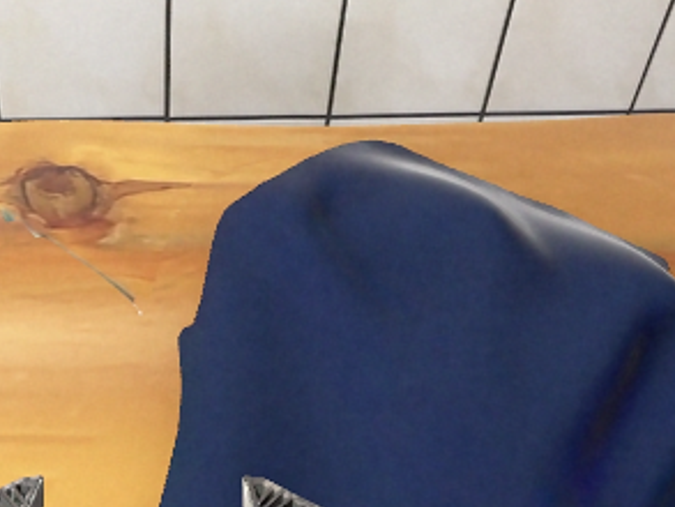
1. What's the camera's distance to the spot at pixel (236, 150)? Report lengths in cm. Number only.
52.4
2. How far does the camera sit from the spot at pixel (590, 107)? Report lengths in cm. Number only.
105.4
3. From the camera's point of view, is the spot at pixel (662, 273) or the spot at pixel (155, 65) farther away?
spot at pixel (155, 65)
